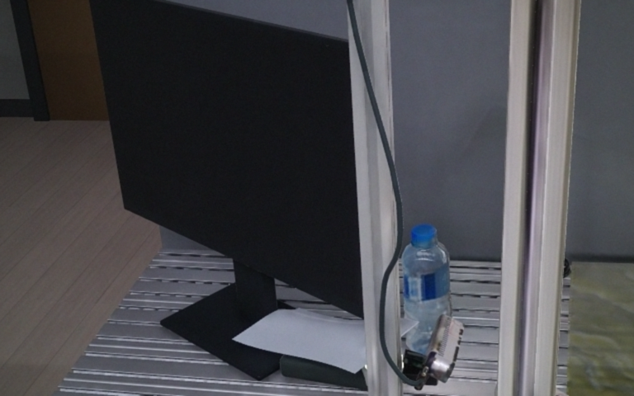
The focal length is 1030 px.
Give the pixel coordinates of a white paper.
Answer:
(299, 325)

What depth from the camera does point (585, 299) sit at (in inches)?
55.44

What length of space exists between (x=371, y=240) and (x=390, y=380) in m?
0.157

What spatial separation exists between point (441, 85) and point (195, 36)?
0.378 meters

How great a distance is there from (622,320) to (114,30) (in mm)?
775

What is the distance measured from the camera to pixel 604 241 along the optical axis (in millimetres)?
1491

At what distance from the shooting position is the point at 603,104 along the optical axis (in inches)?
55.30

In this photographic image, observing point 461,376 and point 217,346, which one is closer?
point 461,376

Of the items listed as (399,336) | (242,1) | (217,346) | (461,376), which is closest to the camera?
(399,336)

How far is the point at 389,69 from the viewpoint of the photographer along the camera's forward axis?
0.909 metres

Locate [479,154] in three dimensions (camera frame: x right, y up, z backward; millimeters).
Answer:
(232, 62, -1476)

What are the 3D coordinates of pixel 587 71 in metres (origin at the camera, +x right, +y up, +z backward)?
(0.364, 0.171, -1.390)

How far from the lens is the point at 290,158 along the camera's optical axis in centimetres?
119.5

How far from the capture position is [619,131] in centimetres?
141.6

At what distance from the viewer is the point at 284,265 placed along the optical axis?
1280 millimetres

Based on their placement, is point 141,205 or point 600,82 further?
point 141,205

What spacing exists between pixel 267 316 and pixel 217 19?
1.330 feet

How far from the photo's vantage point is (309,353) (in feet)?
4.110
